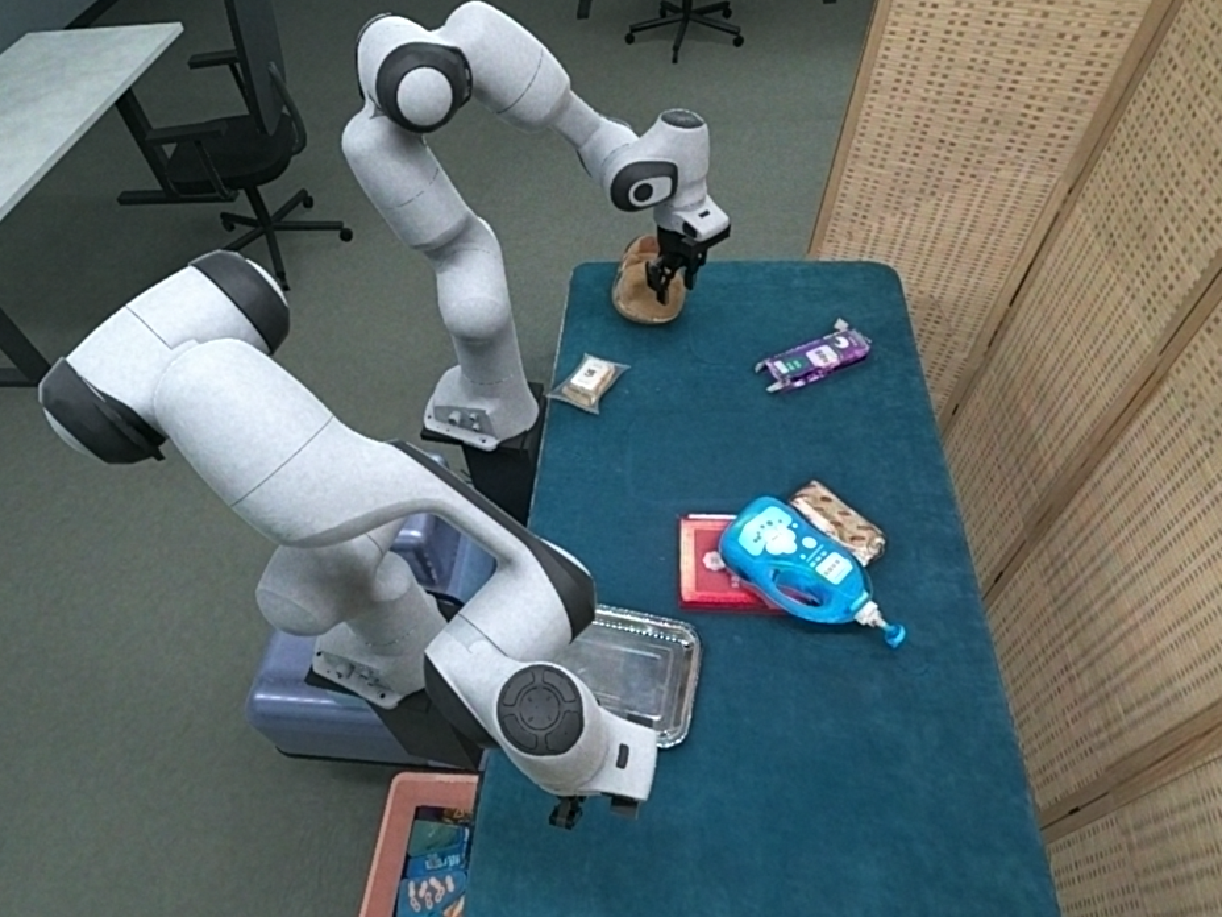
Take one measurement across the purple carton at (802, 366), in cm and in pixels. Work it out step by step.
Physical size: about 20.5 cm
Edges: (771, 384), (862, 333)
Apparent size = sqrt((862 - 771)^2 + (384 - 333)^2) = 104 px
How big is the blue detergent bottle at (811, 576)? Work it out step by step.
Physical size: about 21.8 cm
Edges: (733, 520), (858, 611)
Apparent size = sqrt((858 - 733)^2 + (611 - 520)^2) = 155 px
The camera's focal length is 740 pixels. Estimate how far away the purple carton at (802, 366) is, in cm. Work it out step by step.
Depth = focal length * physical size / apparent size = 740 * 20.5 / 104 = 145.9 cm
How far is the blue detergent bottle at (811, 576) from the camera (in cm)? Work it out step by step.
Depth = focal length * physical size / apparent size = 740 * 21.8 / 155 = 104.1 cm
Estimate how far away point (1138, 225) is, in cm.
124.2
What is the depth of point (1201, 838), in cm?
106.1
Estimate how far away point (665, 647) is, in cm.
113.5
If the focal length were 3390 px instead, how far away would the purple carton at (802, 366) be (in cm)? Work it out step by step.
Depth = focal length * physical size / apparent size = 3390 * 20.5 / 104 = 668.2 cm
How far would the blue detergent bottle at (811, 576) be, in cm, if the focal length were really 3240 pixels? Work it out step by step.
Depth = focal length * physical size / apparent size = 3240 * 21.8 / 155 = 455.7 cm
